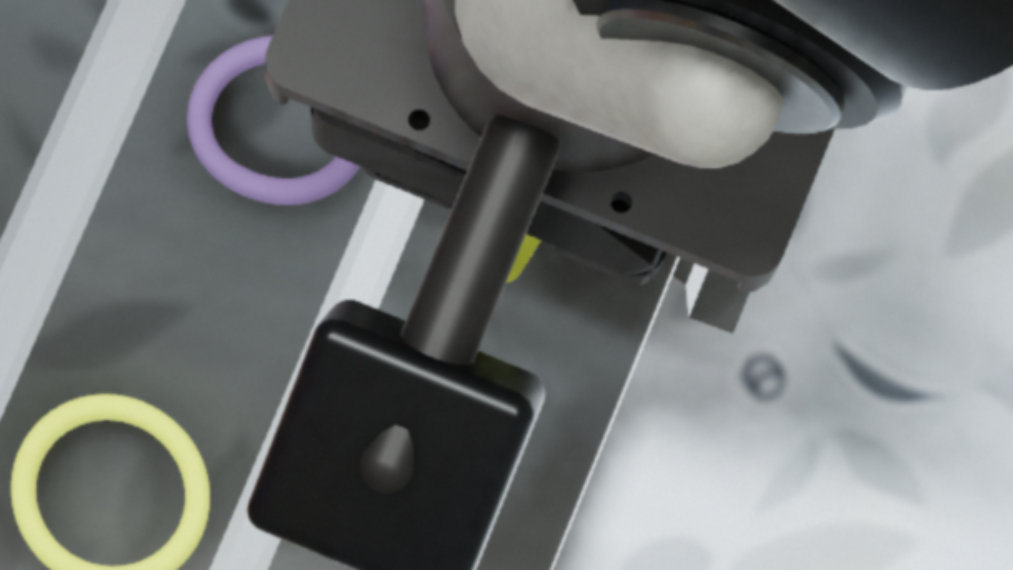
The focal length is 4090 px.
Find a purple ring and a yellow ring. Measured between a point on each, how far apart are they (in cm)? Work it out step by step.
Purple ring: at (227, 60), depth ≈ 88.7 cm
Yellow ring: at (189, 469), depth ≈ 86.4 cm
Difference across the image ≈ 8.8 cm
Depth difference = 88.7 - 86.4 = 2.3 cm
Distance = √(difference across the image² + depth difference²) = √(8.8² + 2.3²) = 9.1 cm
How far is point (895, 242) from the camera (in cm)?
88.3
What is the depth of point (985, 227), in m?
0.88
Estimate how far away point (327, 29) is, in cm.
75.3
